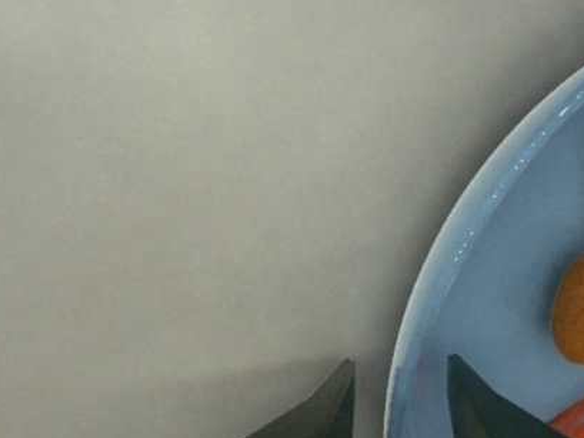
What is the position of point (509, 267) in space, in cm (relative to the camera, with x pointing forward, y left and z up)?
(12.2, -6.2, -1.4)

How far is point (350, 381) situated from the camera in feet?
0.34

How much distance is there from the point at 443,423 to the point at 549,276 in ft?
0.18

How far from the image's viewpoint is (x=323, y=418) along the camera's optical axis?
0.274 ft

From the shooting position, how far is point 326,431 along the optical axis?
0.261ft

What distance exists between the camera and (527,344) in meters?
0.14

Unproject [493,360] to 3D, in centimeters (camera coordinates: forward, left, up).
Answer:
(13.4, -6.2, -4.4)

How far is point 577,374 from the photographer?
14.9 centimetres

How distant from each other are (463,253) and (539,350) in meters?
0.08

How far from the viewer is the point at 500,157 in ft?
0.27

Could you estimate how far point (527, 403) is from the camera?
146 mm

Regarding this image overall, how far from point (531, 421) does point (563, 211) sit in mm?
70

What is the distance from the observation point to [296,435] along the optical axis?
0.08 m

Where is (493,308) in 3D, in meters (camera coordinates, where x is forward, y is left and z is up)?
(0.126, -0.059, -0.027)

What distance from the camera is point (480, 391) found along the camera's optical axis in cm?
8.7
